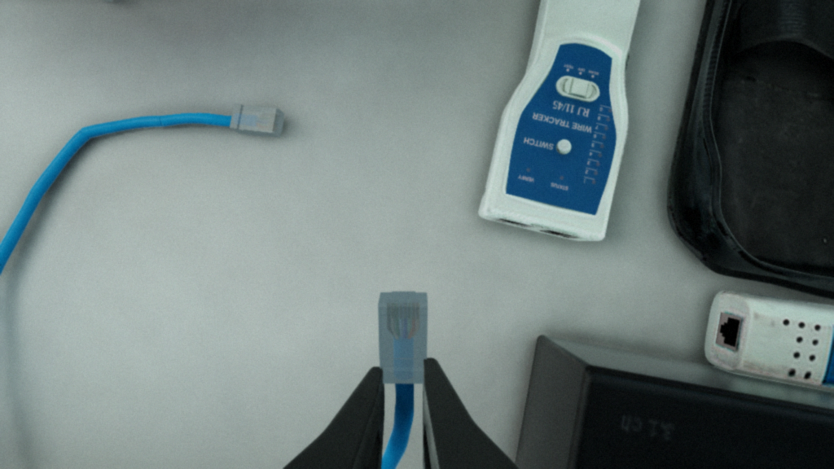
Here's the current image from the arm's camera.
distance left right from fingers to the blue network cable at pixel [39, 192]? left: 0.169 m
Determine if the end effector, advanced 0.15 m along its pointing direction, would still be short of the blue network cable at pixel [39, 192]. no
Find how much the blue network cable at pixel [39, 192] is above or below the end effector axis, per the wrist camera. up: 0.016 m
